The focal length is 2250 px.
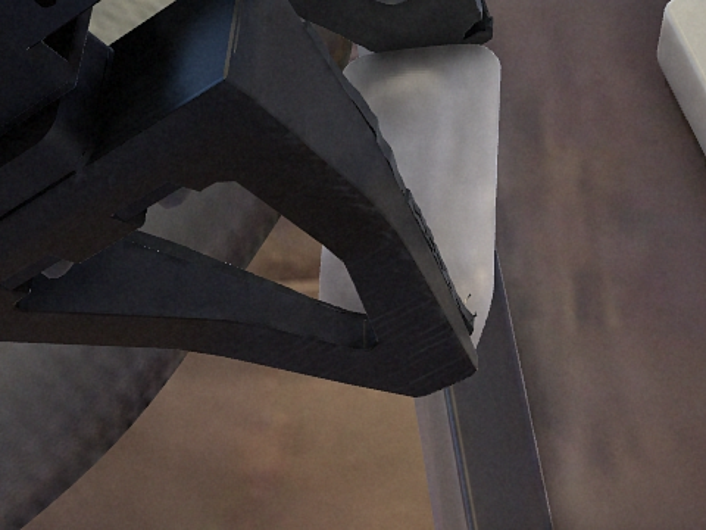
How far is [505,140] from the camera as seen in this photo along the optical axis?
0.524 m

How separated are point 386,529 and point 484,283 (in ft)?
2.931

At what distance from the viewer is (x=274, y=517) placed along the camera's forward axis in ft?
3.977

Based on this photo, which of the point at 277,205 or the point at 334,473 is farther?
the point at 334,473

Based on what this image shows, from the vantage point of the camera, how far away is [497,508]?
0.446 m

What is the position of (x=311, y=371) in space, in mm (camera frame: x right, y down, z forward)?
(-6, 15, 310)

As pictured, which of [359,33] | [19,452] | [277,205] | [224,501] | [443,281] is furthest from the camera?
[224,501]

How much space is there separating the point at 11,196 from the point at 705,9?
11.64 inches

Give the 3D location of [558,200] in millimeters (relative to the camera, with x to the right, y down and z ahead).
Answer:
(47, -15, 511)

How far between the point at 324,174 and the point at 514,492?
0.195 m

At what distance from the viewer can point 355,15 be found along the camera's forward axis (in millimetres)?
354

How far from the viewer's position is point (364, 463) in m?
1.239

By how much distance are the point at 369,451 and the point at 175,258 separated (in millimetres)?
950

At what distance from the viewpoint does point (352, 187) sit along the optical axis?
0.887 feet

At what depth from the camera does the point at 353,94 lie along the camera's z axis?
27.7 cm

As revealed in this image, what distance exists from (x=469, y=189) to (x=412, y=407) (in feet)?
3.064

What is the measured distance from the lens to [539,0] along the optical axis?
0.557m

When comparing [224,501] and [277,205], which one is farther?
[224,501]

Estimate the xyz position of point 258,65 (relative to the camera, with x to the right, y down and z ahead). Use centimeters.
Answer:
(-1.1, -2.2, 25.0)

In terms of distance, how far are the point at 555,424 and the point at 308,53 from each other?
217 mm

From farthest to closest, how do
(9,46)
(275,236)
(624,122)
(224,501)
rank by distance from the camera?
(275,236) > (224,501) > (624,122) > (9,46)

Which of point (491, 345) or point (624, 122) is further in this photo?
point (624, 122)

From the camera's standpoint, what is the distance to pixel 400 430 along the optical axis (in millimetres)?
1254
